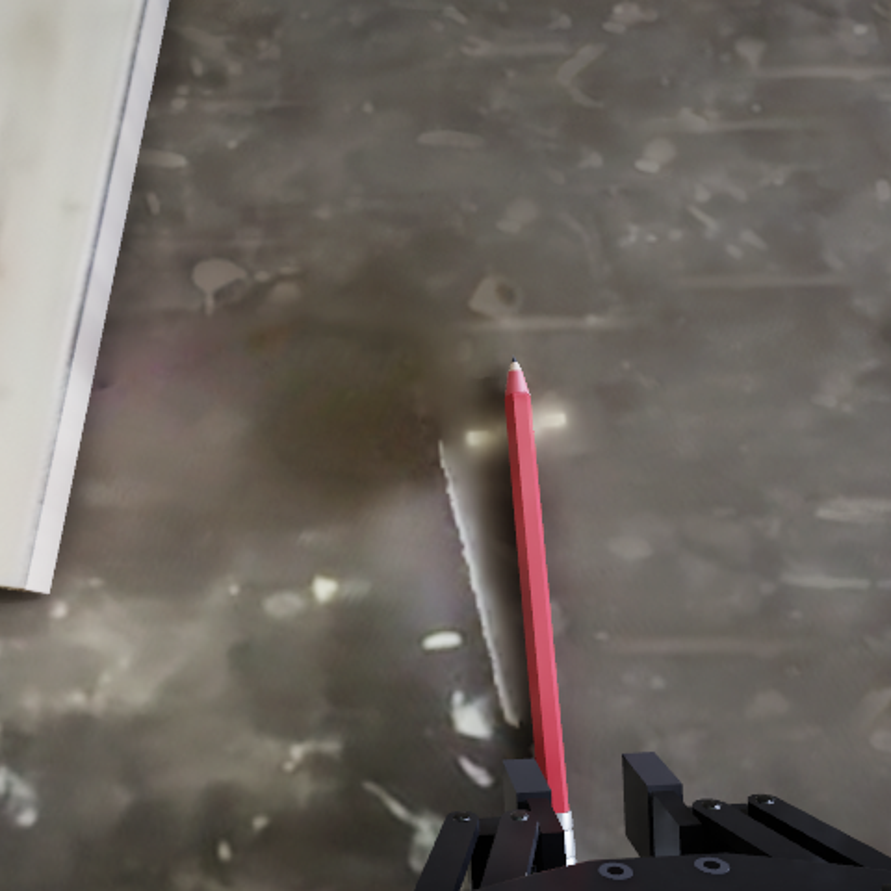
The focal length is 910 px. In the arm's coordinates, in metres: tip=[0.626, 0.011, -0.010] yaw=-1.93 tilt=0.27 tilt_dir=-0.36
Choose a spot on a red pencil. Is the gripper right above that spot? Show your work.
Red pencil: at (520, 426)
Where the gripper would land: (557, 781)
Gap right in the picture: about -0.002 m
Gap up in the picture: about 0.087 m
Picture right, in the arm's axes = (cos(yaw), sin(yaw)) = (cos(-1.93), sin(-1.93)) = (-0.352, -0.936)
Picture up, in the arm's axes = (-sin(yaw), cos(yaw)) = (0.936, -0.352)
Move = gap right * picture right + gap up * picture up = -0.002 * (-0.352, -0.936) + 0.087 * (0.936, -0.352) = (0.082, -0.029) m
New position = tip + move = (0.626, 0.011) + (0.082, -0.029) = (0.708, -0.018) m
Distance to move = sqrt(0.082^2 + (-0.029)^2) = 0.087 m
Lined up (within 0.02 m)? 0.087 >= 0.02, so no
